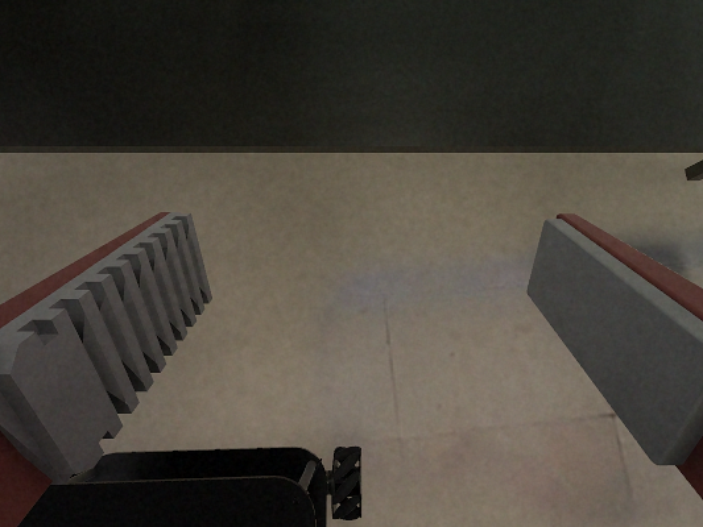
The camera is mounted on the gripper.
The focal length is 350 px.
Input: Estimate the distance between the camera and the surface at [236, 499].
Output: 63.8 centimeters.
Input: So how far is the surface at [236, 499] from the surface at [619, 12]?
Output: 146.3 centimeters.
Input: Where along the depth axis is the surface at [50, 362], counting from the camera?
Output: 4.0 centimeters.
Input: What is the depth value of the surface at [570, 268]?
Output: 5.9 centimeters.
